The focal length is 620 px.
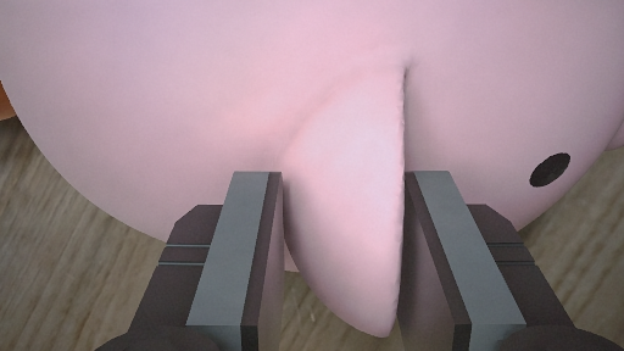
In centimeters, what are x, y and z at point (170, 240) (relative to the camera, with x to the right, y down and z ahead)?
(-1.8, 0.8, 7.8)

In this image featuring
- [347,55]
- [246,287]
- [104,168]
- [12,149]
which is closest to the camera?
[246,287]

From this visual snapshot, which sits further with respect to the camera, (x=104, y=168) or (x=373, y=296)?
(x=104, y=168)

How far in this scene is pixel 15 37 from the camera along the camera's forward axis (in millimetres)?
111

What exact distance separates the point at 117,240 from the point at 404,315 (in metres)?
0.204

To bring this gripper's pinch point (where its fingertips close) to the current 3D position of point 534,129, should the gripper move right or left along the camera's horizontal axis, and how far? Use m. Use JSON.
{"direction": "right", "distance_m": 0.032}

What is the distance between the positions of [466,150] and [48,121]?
7.6 centimetres

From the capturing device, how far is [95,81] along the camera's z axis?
103 millimetres

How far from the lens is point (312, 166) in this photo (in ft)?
0.283

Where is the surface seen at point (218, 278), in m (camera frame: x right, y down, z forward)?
(-0.010, 0.011, 0.063)

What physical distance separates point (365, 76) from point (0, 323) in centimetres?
25.8

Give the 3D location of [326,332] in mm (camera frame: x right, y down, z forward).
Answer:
(6, 65, 255)

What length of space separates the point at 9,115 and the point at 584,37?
9.07 inches

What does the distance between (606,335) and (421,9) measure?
0.193 meters

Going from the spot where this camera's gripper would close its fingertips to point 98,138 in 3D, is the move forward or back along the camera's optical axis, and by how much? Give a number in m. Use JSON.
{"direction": "forward", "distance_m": 0.021}

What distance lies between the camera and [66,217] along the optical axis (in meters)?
0.269

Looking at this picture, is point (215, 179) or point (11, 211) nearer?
point (215, 179)

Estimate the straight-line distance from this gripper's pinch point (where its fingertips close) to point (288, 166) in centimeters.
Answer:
1.5

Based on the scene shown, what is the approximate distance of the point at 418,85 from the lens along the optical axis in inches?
3.68

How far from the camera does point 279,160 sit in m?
0.096

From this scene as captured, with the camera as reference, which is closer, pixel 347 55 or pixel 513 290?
pixel 513 290

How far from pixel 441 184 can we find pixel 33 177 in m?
0.232

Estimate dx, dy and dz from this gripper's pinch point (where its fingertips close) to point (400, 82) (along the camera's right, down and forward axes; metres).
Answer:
(0.009, -0.024, 0.000)

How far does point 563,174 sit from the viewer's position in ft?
0.366

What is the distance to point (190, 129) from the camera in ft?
0.328

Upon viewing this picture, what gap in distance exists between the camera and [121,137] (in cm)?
10.6

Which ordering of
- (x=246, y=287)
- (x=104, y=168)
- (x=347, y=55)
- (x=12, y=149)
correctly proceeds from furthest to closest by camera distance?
1. (x=12, y=149)
2. (x=104, y=168)
3. (x=347, y=55)
4. (x=246, y=287)
